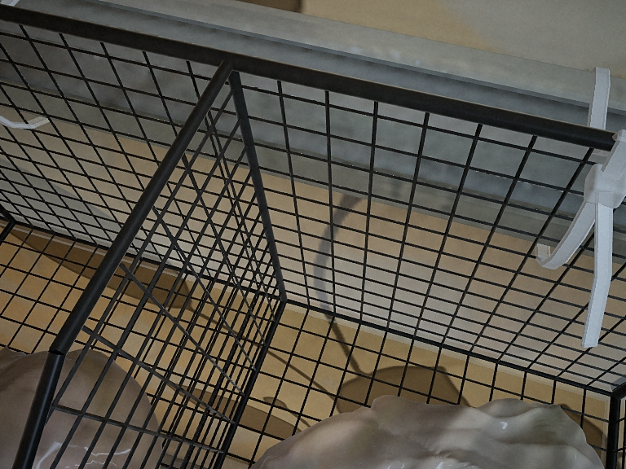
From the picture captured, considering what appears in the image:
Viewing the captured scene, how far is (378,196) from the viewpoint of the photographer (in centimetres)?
14.3

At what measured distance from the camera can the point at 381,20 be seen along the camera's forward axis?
0.485 feet

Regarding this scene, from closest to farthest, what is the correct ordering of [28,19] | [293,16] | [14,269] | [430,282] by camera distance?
[28,19]
[293,16]
[430,282]
[14,269]

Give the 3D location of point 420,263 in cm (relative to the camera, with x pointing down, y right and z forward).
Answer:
(0.8, 2.9, 16.6)

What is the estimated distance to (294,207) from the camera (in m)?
0.161

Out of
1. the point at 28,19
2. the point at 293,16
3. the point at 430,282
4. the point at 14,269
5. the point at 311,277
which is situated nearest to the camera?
the point at 28,19

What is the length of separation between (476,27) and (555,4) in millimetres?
17

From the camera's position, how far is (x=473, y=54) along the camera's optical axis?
0.142 metres

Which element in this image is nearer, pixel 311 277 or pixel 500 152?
pixel 500 152

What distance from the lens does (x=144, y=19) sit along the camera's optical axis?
160mm

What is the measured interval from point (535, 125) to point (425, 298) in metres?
0.087

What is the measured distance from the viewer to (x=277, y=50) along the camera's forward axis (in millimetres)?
153

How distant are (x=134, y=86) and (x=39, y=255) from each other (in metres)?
0.119

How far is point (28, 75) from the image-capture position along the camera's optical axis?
169 millimetres

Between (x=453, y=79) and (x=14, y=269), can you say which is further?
(x=14, y=269)

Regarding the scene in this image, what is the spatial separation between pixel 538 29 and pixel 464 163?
0.035 meters

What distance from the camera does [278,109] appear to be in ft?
0.455

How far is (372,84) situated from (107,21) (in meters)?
0.087

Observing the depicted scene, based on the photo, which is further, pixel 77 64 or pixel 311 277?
pixel 311 277

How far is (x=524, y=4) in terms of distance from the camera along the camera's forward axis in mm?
133

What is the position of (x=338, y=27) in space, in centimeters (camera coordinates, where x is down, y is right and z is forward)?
(-5.0, 0.6, 14.8)

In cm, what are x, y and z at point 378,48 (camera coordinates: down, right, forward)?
(-4.4, 1.5, 14.3)

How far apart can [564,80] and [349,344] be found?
11.5 cm
